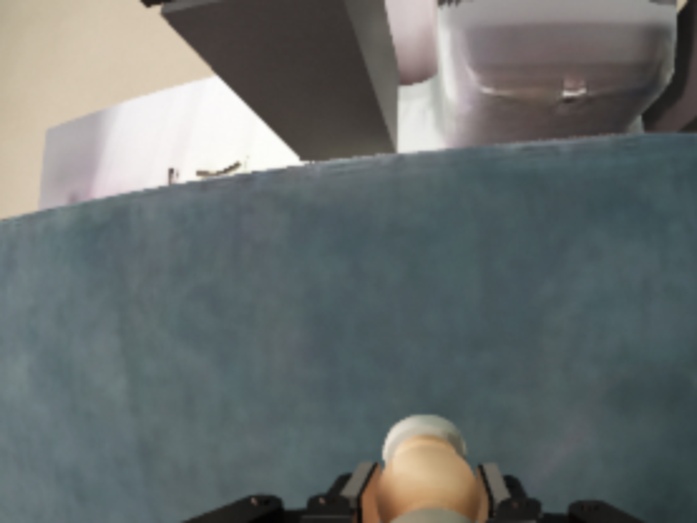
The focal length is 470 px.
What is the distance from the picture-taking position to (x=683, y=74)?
0.427 metres

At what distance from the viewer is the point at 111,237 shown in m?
0.290

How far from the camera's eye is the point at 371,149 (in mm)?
617

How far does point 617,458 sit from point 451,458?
133 mm

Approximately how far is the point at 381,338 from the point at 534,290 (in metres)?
0.084

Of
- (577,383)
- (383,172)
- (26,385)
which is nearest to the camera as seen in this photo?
(577,383)

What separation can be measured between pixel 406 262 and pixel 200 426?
15.6 centimetres

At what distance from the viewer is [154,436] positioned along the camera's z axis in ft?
0.888

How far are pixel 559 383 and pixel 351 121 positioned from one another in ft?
1.278

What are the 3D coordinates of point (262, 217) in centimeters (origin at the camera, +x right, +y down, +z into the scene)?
(-4.9, -2.5, 26.7)

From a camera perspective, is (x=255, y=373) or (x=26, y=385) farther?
(x=26, y=385)

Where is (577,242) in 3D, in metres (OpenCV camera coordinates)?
(0.120, -0.010, 0.229)

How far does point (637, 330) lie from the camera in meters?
0.217

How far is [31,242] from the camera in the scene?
30.9cm

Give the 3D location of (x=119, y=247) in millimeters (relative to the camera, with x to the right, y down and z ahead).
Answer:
(-151, -8, 288)

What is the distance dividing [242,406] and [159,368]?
0.060m

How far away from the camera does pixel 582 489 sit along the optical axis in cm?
21.4

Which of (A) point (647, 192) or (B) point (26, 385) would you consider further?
(B) point (26, 385)

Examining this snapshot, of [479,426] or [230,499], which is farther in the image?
[230,499]

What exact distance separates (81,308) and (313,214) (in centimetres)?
17.7

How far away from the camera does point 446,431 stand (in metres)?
0.173

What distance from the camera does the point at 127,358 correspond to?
0.917 ft

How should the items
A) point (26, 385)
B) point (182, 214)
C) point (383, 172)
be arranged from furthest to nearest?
point (26, 385) > point (182, 214) > point (383, 172)
